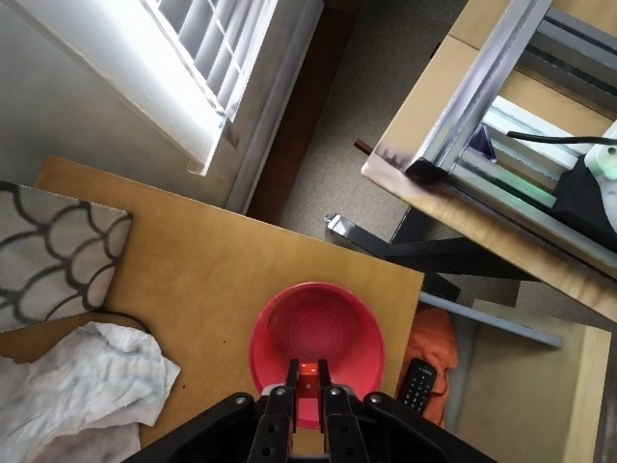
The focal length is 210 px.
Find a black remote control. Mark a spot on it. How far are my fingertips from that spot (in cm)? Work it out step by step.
Where the fingertips would meet: pixel (308, 373), depth: about 14.6 cm
Black remote control: pixel (422, 370), depth: about 40.3 cm
Forward = object depth - fingertip depth = 40.3 - 14.6 = 25.7 cm
Right of the fingertips: about 21.9 cm
Down from the fingertips: about 16.9 cm
Straight-line distance = sqrt(forward^2 + right^2 + down^2) = sqrt(25.7^2 + 21.9^2 + 16.9^2) = 37.8 cm
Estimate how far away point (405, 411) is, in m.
0.090
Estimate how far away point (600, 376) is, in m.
0.269
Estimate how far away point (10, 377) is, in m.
0.198
